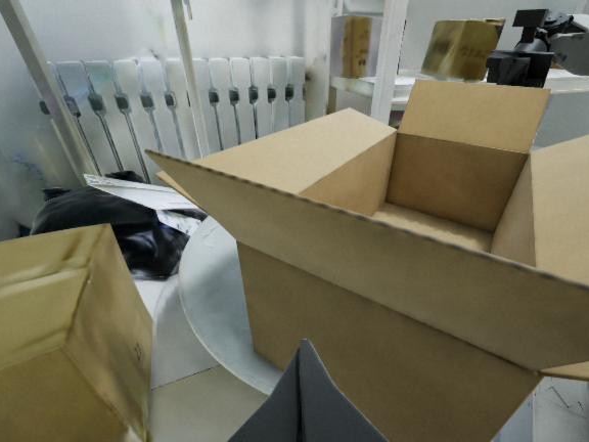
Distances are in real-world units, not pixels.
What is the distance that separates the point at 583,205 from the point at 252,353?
14.91 inches

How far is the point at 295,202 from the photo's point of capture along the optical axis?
4.62 inches

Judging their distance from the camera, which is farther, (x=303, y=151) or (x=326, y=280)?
(x=303, y=151)

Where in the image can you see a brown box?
(449,46)

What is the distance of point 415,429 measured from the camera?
0.230 meters

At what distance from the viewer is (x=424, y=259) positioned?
0.102 meters

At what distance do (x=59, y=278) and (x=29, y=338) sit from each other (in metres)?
0.084

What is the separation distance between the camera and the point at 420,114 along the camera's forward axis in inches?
21.43

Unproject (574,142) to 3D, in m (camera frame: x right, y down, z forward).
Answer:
(0.410, -0.114, 0.400)

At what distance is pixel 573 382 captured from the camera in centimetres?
64.9

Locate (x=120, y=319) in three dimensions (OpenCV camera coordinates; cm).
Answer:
(-24.0, 13.8, 41.1)

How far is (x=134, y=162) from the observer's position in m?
1.029

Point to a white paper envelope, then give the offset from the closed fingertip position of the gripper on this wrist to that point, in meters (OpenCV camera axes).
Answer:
[164, 197], offset (-0.348, -0.109, 0.687)

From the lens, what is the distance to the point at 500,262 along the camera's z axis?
0.081 metres

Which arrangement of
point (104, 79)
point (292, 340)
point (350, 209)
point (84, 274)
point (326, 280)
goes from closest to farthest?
point (326, 280), point (292, 340), point (84, 274), point (350, 209), point (104, 79)

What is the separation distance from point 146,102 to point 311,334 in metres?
0.983

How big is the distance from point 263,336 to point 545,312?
0.273 meters

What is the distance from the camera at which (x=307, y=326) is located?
0.257 m

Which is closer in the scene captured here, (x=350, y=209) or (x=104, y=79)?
(x=350, y=209)
